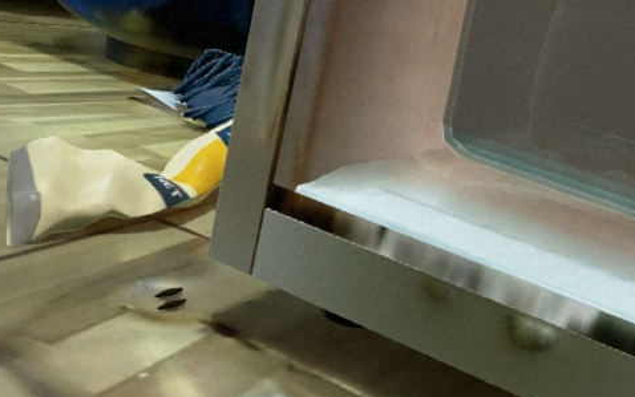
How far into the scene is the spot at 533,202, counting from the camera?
Approximately 39.0 cm.
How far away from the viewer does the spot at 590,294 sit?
Approximately 27.2 cm.
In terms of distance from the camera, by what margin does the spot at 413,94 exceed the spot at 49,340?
Approximately 5.2 cm.
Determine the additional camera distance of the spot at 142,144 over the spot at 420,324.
Approximately 34.9 cm.
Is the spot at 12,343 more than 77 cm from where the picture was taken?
No.
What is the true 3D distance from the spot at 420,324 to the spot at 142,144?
Approximately 40.8 cm.
